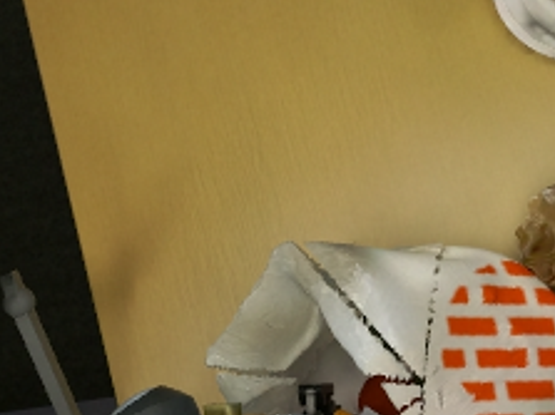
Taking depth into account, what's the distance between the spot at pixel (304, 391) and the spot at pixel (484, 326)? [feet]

It comes to 0.7 feet.

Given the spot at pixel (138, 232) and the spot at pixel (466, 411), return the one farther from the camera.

The spot at pixel (138, 232) is farther.

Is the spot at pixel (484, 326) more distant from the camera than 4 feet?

Yes.

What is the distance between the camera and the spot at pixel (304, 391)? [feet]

It's about 5.0 feet away.

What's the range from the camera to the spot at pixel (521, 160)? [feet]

The depth is 5.5 feet.

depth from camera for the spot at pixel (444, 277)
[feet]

Around 5.1 feet.

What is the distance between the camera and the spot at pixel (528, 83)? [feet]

The camera is 5.5 feet from the spot at pixel (528, 83).

